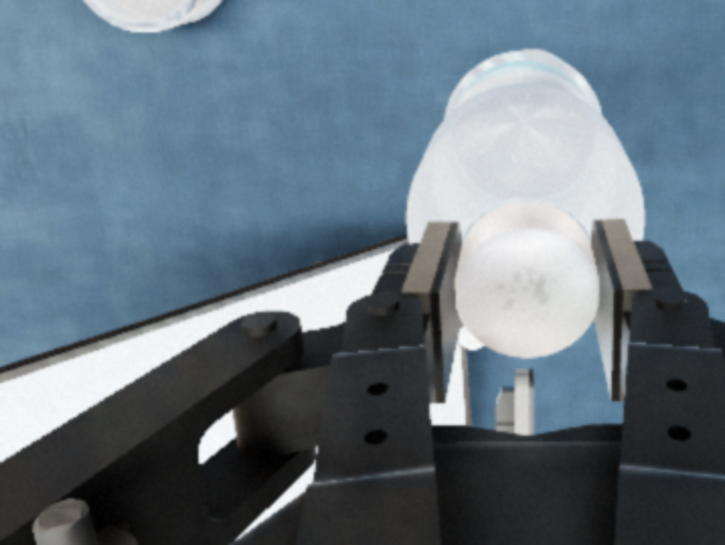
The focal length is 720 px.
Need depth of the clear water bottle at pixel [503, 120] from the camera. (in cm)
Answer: About 16.5 centimeters.
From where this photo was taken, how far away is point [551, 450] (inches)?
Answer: Point [551, 450] sits about 3.3 inches away.
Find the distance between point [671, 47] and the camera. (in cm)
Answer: It's roughly 33.3 centimeters from the lens.
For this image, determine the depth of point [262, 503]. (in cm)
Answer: 11.7 centimeters, roughly.
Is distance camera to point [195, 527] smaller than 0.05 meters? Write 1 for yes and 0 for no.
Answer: 0
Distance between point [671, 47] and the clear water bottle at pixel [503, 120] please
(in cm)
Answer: I'd say 22.2 centimeters.
